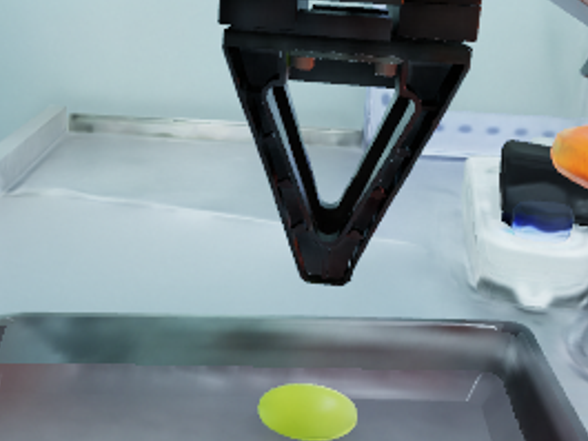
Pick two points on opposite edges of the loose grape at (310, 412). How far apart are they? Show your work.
Actual span: about 3.1 cm
Edges: (259, 412), (356, 412)
Apparent span = 356 - 259 = 97 px
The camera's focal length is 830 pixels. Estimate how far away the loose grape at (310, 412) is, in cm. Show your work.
Distance = focal length * actual span / apparent span = 830 * 3.1 / 97 = 26.5 cm
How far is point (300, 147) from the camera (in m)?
0.264
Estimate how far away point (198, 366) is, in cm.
29.3
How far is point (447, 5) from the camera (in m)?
0.205
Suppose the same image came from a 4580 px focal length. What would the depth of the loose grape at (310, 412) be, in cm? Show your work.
Distance = focal length * actual span / apparent span = 4580 * 3.1 / 97 = 146.4 cm
